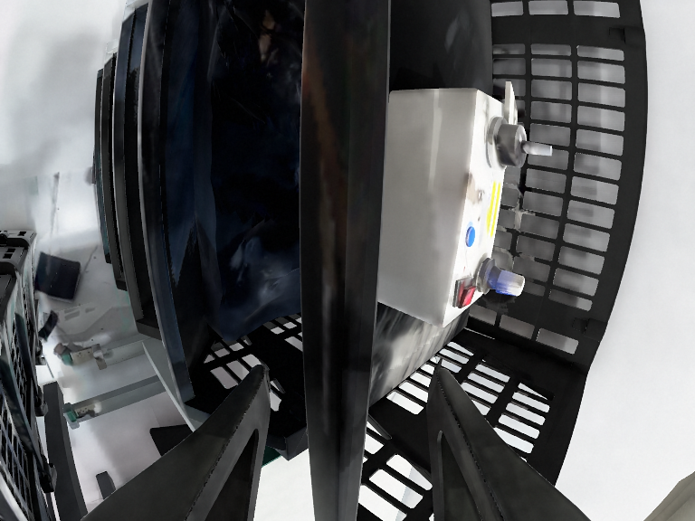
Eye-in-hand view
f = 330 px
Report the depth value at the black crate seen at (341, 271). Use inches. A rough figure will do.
3in
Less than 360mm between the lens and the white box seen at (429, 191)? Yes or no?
yes
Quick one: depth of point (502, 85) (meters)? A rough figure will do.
0.34m
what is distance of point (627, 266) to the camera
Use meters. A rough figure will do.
0.28m
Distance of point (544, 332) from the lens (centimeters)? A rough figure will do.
37cm
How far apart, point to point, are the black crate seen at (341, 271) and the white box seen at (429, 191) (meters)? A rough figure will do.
0.12m
